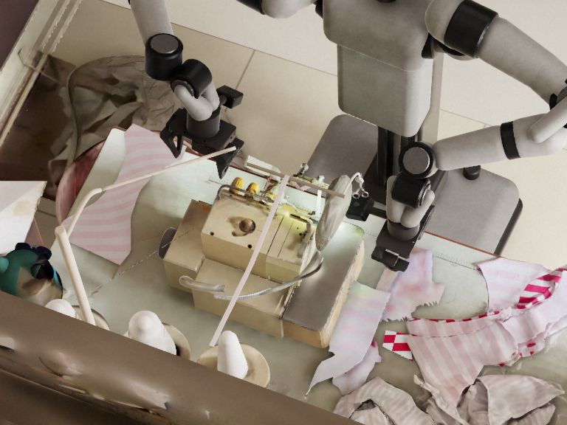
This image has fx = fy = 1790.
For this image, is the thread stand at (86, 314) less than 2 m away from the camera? no
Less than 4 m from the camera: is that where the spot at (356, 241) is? yes
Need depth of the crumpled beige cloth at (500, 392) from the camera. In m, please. I'd estimate 3.18 m.
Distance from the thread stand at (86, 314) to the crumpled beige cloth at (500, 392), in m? Approximately 0.77 m.
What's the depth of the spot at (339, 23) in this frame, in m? Close to 3.16 m.
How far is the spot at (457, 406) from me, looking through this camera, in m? It's roughly 3.19 m from the lens.
